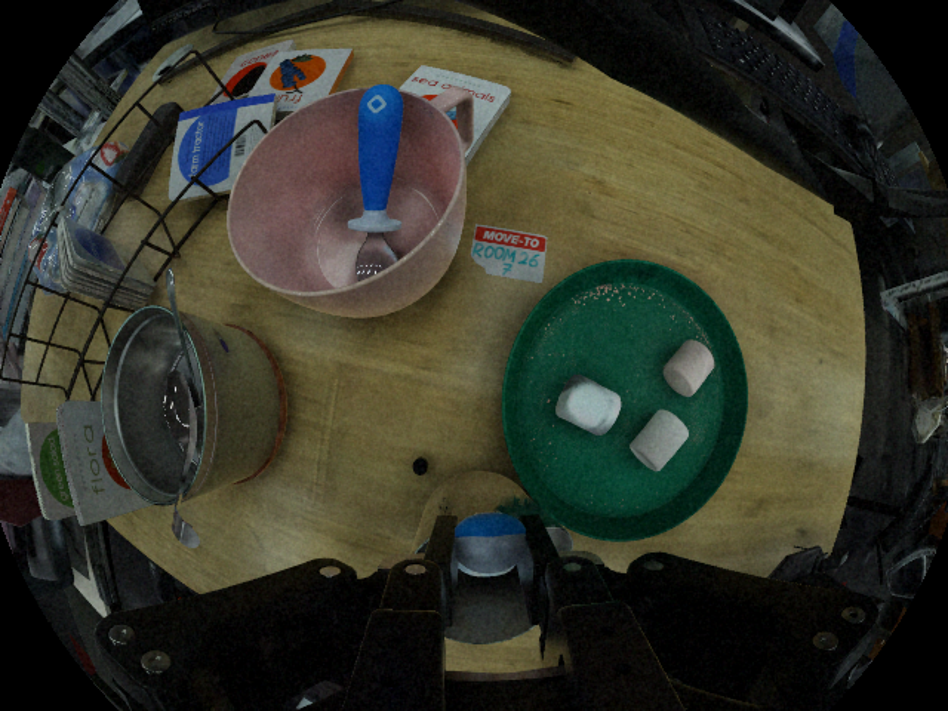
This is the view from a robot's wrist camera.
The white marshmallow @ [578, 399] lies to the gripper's right.
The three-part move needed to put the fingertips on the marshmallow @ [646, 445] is 100 millimeters right, 19 millimeters up and 77 millimeters forward.
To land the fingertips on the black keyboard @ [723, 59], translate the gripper 240 millimeters right, 362 millimeters up and 38 millimeters forward.
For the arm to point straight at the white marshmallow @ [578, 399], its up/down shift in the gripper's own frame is 49 millimeters up.
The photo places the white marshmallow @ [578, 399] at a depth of 185 millimeters.
